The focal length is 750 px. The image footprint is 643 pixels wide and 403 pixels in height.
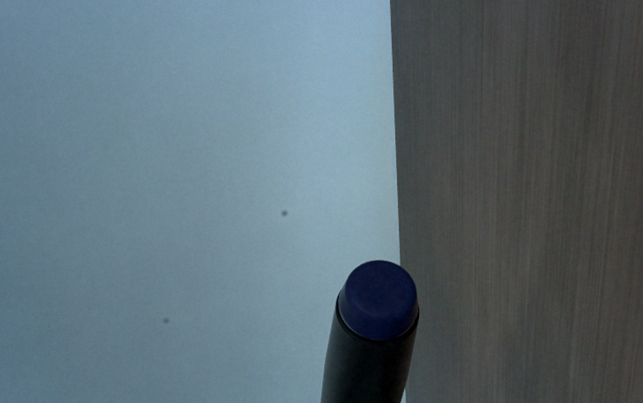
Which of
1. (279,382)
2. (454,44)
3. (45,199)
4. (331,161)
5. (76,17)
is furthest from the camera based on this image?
(279,382)

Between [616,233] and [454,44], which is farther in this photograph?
[454,44]

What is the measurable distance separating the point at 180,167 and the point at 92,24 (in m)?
0.102

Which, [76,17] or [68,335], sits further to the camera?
[68,335]

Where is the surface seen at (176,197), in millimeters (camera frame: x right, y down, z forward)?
(-95, -3, 487)

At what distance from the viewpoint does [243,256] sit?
0.516 meters

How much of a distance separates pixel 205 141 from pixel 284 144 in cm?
5.1

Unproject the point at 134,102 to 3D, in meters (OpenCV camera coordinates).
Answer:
(-0.114, -0.060, 0.457)

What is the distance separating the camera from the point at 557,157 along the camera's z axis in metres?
0.289

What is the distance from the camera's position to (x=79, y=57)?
0.439 metres

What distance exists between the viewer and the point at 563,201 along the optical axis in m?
0.289

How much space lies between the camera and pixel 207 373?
21.59 inches

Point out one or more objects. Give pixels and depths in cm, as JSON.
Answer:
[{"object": "black pen barrel", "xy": [359, 398], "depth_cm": 10.3}]

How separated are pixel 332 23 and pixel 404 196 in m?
0.122

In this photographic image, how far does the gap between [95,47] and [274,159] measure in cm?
13.1

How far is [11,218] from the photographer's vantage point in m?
0.468

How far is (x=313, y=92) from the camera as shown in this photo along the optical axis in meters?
0.480

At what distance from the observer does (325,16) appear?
1.516 feet
